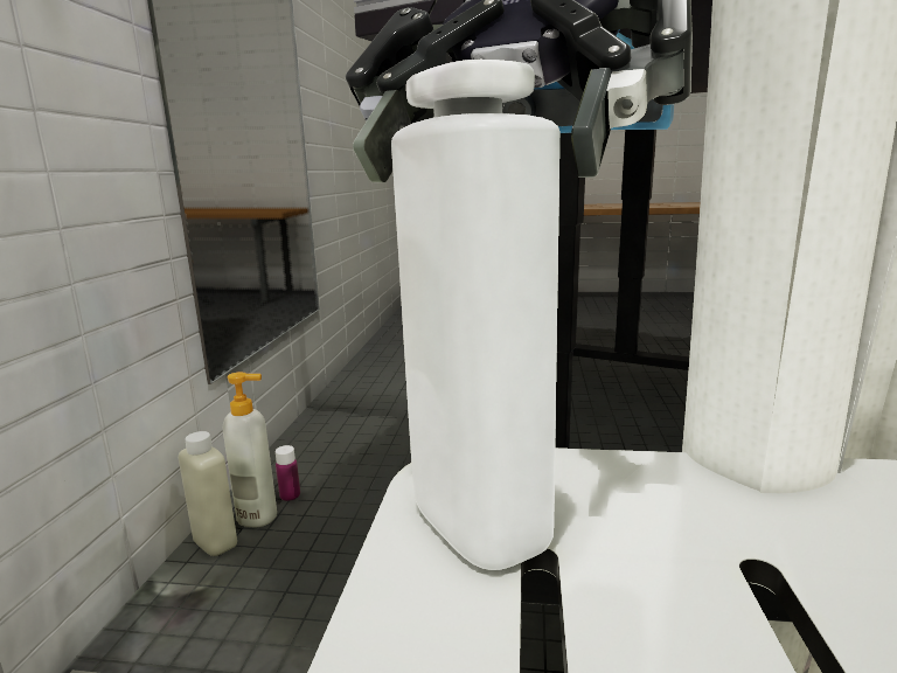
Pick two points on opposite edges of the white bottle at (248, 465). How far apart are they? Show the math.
True size ≈ 30.5 cm
Opposite edges: (238, 371), (256, 526)
Size in the image = √((256 − 238)² + (526 − 371)²) = 156 px
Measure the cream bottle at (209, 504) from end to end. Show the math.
True size ≈ 22.3 cm
Opposite edges: (196, 432), (218, 554)
Size in the image = √((218 − 196)² + (554 − 432)²) = 124 px
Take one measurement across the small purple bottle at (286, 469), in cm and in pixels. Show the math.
True size ≈ 11.2 cm
Opposite edges: (284, 446), (290, 499)
Size in the image = √((290 − 284)² + (499 − 446)²) = 53 px
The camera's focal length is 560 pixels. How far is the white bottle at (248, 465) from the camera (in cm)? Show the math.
Depth = focal length × true size ÷ size in the image = 560 × 30.5 ÷ 156 = 109.5 cm
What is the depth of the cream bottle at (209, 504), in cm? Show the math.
Depth = focal length × true size ÷ size in the image = 560 × 22.3 ÷ 124 = 100.7 cm
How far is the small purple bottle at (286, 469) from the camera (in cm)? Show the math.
Depth = focal length × true size ÷ size in the image = 560 × 11.2 ÷ 53 = 118.3 cm
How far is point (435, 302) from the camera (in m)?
0.215
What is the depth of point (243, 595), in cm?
89.8
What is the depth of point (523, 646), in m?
0.787
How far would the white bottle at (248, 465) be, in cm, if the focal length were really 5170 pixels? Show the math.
Depth = focal length × true size ÷ size in the image = 5170 × 30.5 ÷ 156 = 1010.8 cm
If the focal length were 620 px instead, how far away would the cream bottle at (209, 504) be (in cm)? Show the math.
Depth = focal length × true size ÷ size in the image = 620 × 22.3 ÷ 124 = 111.5 cm
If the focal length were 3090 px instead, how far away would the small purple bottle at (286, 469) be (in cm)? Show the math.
Depth = focal length × true size ÷ size in the image = 3090 × 11.2 ÷ 53 = 653.0 cm
